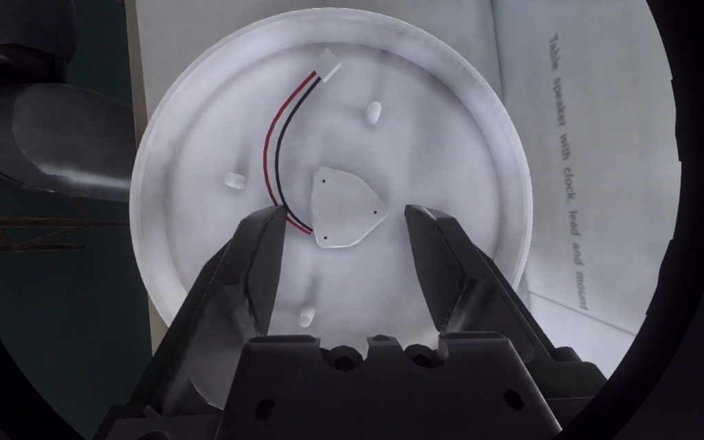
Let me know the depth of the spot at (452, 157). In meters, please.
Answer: 0.120 m
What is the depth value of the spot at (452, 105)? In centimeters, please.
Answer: 11.9 cm
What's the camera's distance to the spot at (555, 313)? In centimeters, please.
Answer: 17.2 cm
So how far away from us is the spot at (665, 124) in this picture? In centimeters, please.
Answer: 10.2 cm
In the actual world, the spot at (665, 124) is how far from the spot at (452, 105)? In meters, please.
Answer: 0.084 m
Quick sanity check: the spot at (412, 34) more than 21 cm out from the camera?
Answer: nope
